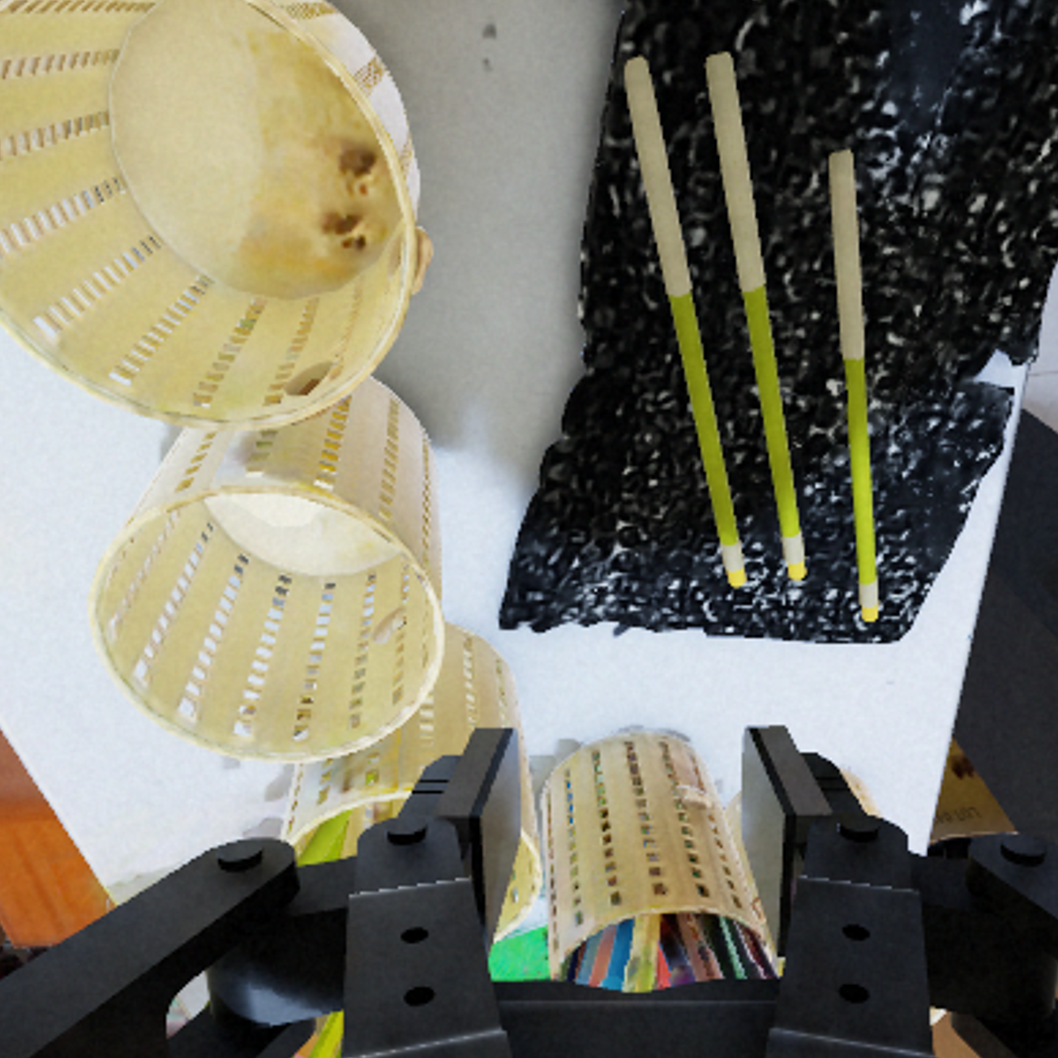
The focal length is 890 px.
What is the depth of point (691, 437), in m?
0.314
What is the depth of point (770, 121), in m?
0.259
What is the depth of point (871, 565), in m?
0.354
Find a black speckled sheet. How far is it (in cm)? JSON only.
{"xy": [963, 115], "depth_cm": 26.7}
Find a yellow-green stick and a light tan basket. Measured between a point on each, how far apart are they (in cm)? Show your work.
Yellow-green stick: pixel (639, 69), depth ≈ 24.2 cm
Light tan basket: pixel (189, 118), depth ≈ 23.7 cm
Offset in the image plane ≈ 12.1 cm
Depth offset = 24.2 - 23.7 = 0.5 cm
Total distance = √(offset in the image plane² + depth offset²) = √(12.1² + 0.5²) = 12.1 cm
